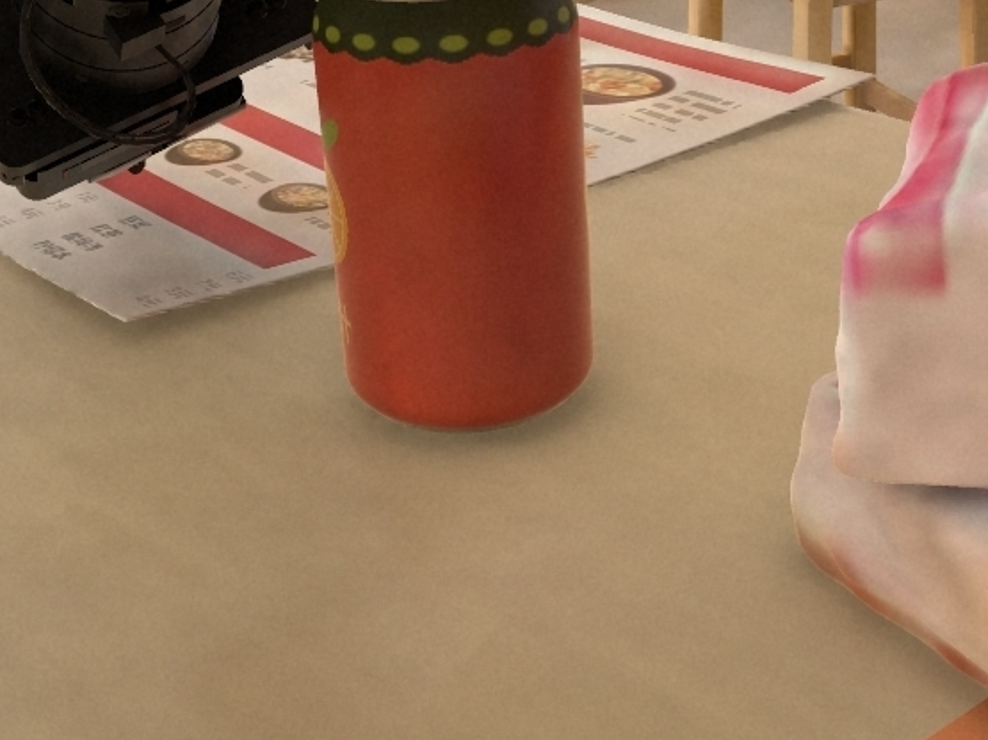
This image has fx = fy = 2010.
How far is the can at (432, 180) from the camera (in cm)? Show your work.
Actual span: about 6.2 cm
Edges: (327, 191), (585, 165)
Apparent span = sqrt((585 - 327)^2 + (191 - 165)^2) = 259 px
Depth = focal length * actual span / apparent span = 2010 * 6.2 / 259 = 48.1 cm
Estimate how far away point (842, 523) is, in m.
0.405
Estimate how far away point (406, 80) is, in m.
0.453
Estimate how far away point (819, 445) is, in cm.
41.0
